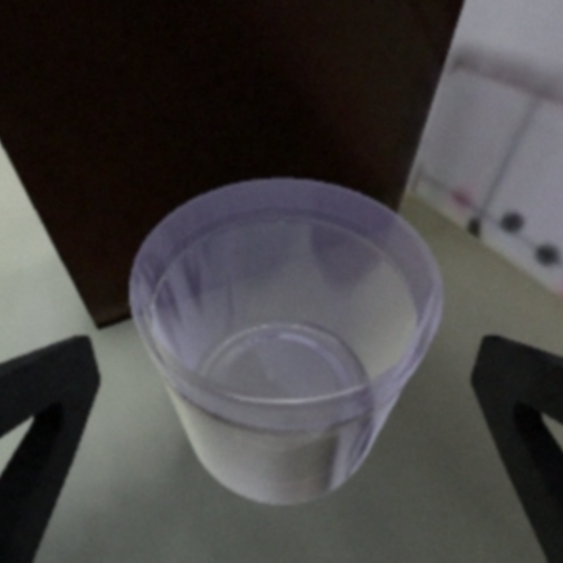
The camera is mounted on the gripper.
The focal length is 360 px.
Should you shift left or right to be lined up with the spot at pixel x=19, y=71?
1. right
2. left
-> 2.
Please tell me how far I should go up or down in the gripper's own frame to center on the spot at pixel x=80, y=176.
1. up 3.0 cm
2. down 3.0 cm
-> 1.
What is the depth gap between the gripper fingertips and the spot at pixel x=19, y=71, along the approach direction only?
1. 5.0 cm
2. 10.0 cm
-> 1.
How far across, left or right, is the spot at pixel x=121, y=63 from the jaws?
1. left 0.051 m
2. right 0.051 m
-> 1.
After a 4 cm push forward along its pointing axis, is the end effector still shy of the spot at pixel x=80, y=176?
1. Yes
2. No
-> 1.
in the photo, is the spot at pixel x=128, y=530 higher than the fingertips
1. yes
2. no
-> 2.
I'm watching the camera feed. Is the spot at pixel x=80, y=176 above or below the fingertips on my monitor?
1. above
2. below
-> 1.
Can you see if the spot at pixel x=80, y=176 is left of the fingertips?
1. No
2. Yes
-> 2.
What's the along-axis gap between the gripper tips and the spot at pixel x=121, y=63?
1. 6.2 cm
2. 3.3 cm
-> 1.
